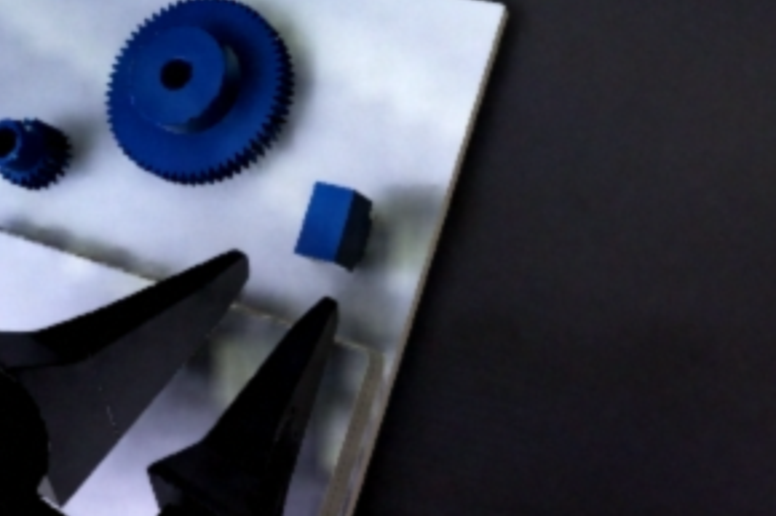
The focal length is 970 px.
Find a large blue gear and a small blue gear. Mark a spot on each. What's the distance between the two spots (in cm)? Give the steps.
Large blue gear: at (231, 86), depth: about 30.1 cm
Small blue gear: at (41, 148), depth: about 31.6 cm
Offset in the image plane: about 6.8 cm
Depth offset = 31.6 - 30.1 = 1.5 cm
Total distance = sqrt(offset in the image plane^2 + depth offset^2) = sqrt(6.8^2 + 1.5^2) = 7.0 cm
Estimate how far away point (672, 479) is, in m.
0.257
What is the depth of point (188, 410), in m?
0.276
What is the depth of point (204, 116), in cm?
29.7
